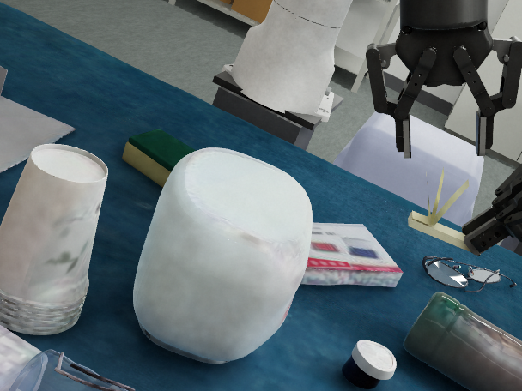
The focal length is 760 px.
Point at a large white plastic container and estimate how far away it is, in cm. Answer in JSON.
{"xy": [197, 260], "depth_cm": 50.4}
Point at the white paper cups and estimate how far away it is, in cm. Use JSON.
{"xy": [48, 287], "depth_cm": 51.4}
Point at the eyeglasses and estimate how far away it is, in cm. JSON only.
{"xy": [432, 267], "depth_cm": 87.8}
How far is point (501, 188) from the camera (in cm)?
75.4
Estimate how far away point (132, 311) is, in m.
0.596
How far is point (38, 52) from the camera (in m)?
0.982
